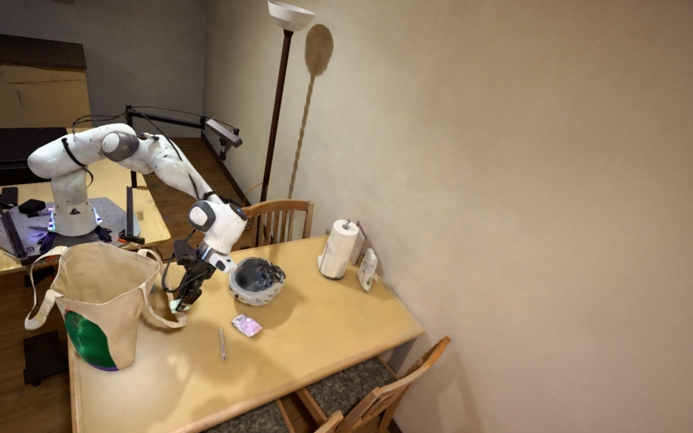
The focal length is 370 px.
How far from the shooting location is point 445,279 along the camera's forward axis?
158.5cm

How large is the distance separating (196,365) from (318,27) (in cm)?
185.4

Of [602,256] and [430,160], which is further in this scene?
[430,160]

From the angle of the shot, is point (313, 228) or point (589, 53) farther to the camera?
point (313, 228)

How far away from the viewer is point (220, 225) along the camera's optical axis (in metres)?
1.079

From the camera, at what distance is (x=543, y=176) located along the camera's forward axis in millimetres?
1192

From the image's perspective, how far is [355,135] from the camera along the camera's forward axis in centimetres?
196.3

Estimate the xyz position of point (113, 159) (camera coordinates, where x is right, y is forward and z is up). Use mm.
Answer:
(-759, 1196, 185)

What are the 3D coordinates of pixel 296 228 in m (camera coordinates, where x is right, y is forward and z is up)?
(-0.360, 2.660, -0.085)

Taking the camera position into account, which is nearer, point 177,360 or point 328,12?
point 177,360

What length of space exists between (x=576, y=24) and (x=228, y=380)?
1571 mm

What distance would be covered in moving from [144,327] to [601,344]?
5.049 feet

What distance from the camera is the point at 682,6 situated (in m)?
0.878

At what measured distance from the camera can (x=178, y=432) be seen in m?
1.100

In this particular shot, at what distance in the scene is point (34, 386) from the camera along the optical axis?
5.822 ft

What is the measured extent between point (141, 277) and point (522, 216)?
1.342 m

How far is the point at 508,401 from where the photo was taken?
140.7 centimetres
